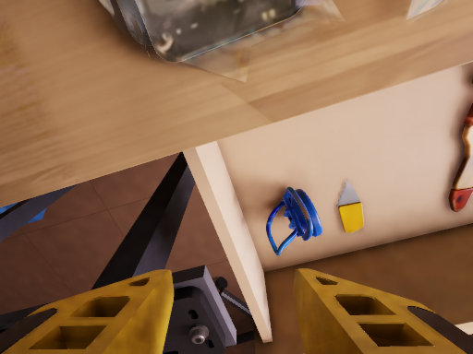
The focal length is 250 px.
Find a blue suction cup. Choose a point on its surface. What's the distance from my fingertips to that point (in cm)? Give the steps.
Where the fingertips would meet: pixel (233, 281), depth ≈ 9.3 cm
Blue suction cup: pixel (300, 206), depth ≈ 25.2 cm
Forward = object depth − fingertip depth = 25.2 − 9.3 = 15.9 cm
Right of the fingertips ≈ 6.6 cm
Down from the fingertips ≈ -1.0 cm
Total distance = √(forward² + right² + down²) = √(15.9² + 6.6² + (-1.0)²) = 17.2 cm
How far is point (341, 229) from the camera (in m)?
0.33
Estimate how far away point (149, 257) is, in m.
0.27
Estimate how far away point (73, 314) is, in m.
0.06
